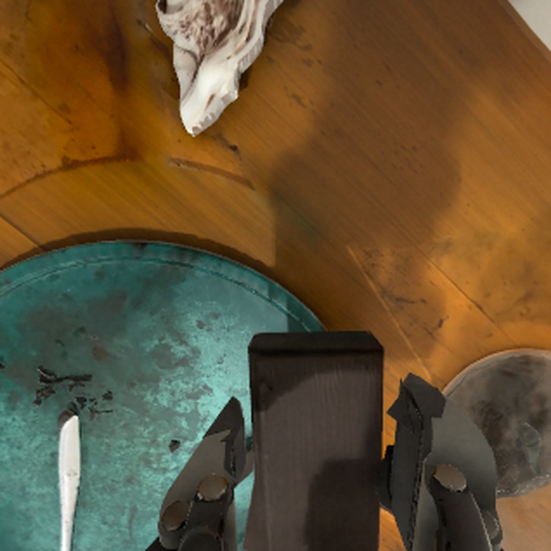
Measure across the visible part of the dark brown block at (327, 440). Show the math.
Real size ≈ 5.7 cm
Opposite edges: (253, 439), (382, 442)
Size in the image = √((382 − 253)² + (442 − 439)²) = 129 px
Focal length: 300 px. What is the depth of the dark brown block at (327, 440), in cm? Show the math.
Distance from the camera = focal length × real size / size in the image = 300 × 5.7 / 129 = 13.3 cm
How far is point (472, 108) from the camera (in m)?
0.185
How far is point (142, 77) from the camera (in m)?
0.175
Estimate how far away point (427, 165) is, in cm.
19.0
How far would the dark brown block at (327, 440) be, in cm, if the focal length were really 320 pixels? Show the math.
Distance from the camera = focal length × real size / size in the image = 320 × 5.7 / 129 = 14.1 cm
